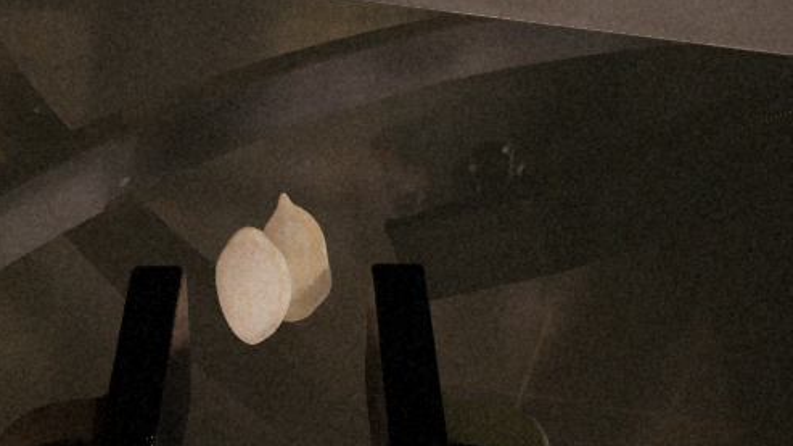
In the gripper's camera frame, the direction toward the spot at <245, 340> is down.
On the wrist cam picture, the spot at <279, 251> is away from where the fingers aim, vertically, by 0.8 centimeters up.
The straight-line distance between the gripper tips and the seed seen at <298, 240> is 1.3 centimeters.
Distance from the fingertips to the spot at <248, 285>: 0.9 centimeters.
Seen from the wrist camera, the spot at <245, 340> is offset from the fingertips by 0.5 centimeters left.
